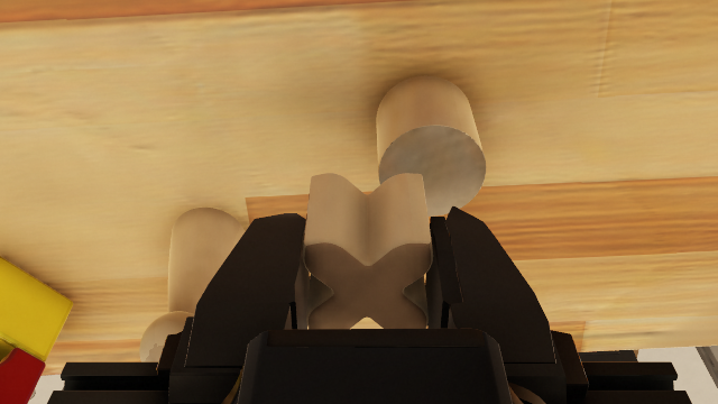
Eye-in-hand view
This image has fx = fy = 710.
### Looking at this photo, would you say point (x=15, y=244) is nearer to the camera than the wooden cross block at (x=347, y=268)? (Y/N)
N

### Which is nearer to us in this shot, point (x=104, y=265) or point (x=607, y=1)? Reply in plain English.
That's point (x=607, y=1).

### Range to point (x=554, y=127), in centimeters? Reply in plain English.
Depth: 21.5 centimetres.

### Estimate how far from the lens point (x=672, y=176) is. [centimeters] Reply in plain English.
Roughly 22.5 centimetres.

### What's the camera depth reading for point (x=481, y=88), in centimeters? Reply in plain English.
Roughly 20.8 centimetres from the viewpoint.

